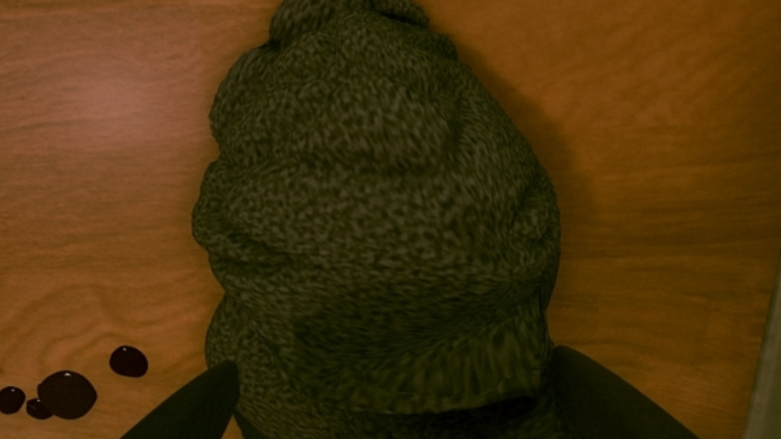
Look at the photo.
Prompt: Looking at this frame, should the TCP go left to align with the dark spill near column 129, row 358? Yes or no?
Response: Yes

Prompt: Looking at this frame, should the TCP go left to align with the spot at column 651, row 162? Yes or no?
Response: No

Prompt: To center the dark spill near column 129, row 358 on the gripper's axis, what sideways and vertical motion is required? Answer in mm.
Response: Left 115 mm; down 41 mm

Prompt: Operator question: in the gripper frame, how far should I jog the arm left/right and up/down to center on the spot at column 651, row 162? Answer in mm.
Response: Right 102 mm; up 46 mm

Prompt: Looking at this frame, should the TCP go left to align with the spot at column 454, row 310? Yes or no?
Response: No

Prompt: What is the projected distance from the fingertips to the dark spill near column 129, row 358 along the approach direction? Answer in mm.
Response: 72 mm

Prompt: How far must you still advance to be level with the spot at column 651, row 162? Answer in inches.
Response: 2.9 in

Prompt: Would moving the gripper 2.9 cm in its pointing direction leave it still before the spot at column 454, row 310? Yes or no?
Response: No

